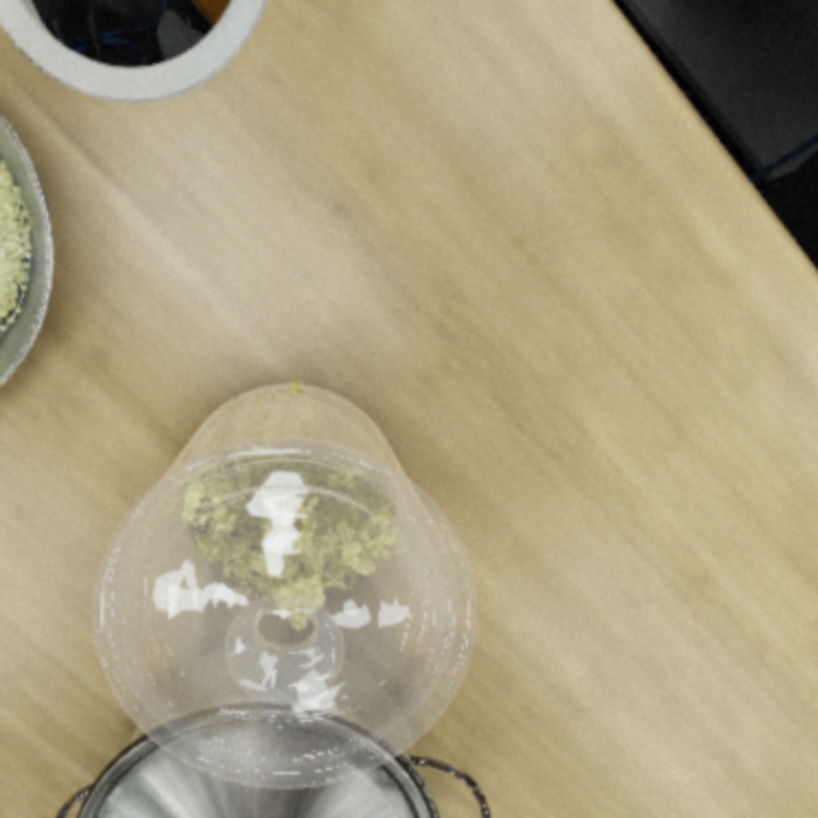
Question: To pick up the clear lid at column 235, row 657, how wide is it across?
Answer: 9.0cm

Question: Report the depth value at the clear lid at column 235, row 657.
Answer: 16.3cm

